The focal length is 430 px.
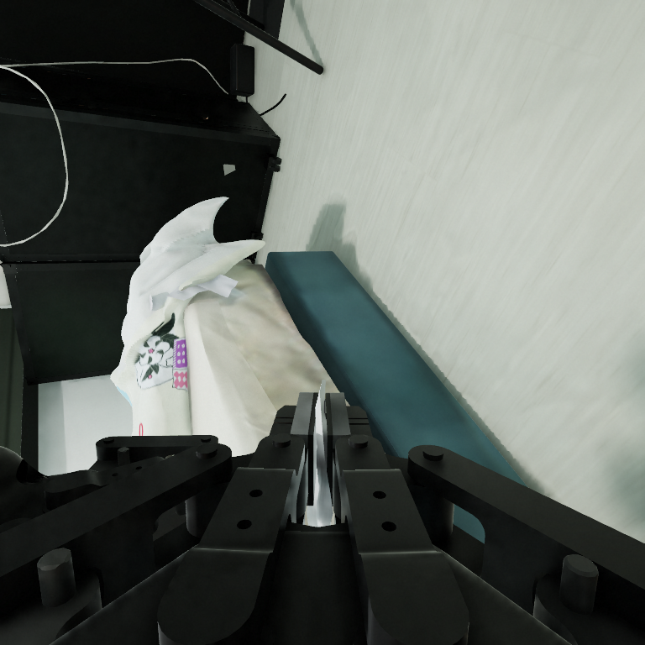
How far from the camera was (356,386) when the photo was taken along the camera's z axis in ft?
2.560

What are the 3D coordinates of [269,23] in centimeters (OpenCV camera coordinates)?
(-18.1, -101.6, 144.8)

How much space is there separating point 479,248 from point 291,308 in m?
0.430

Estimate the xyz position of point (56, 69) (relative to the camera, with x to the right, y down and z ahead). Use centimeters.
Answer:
(-91.2, -86.9, 146.1)

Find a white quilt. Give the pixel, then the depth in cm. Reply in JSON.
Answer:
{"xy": [171, 262], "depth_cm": 86.9}

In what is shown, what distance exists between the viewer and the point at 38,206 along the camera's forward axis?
126.9 cm

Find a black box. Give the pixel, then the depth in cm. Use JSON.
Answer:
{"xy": [243, 60], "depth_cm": 156.5}

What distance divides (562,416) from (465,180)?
0.438m

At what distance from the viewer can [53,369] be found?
1613 millimetres

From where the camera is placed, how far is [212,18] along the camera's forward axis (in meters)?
1.561

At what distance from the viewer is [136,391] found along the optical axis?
36.30 inches

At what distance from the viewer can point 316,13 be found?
118.4 cm

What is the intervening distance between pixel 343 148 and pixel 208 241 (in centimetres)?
46.3

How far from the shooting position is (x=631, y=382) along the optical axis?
1.875 feet

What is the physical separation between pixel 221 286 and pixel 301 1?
0.982 m

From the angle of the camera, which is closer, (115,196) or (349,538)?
(349,538)

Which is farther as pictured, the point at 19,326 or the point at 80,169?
the point at 19,326

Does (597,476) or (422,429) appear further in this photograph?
(422,429)

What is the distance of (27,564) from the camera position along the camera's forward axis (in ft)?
0.229
